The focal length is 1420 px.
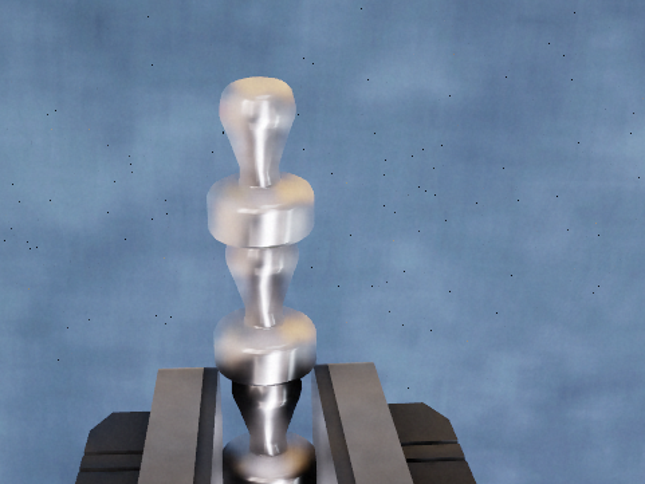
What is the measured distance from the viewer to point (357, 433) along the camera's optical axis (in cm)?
13.7

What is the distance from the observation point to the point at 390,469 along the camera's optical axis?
0.129m

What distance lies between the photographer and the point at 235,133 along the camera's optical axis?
14.0 cm

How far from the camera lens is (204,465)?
130 mm

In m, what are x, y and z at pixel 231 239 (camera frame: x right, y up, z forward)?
(-0.009, 0.000, 0.143)

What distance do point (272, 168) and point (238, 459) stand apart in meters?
0.034

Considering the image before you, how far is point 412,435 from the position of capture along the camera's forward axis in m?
0.147

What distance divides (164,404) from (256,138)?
0.095ft

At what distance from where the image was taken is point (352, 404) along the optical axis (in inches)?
5.69

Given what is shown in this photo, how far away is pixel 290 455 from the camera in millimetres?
156

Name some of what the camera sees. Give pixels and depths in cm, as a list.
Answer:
- small metal rod (283, 215): 14.1 cm

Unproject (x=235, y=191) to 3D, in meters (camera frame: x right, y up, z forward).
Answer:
(-0.009, 0.005, 0.143)

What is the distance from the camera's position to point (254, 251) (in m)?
0.144

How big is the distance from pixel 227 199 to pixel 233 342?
1.6 centimetres
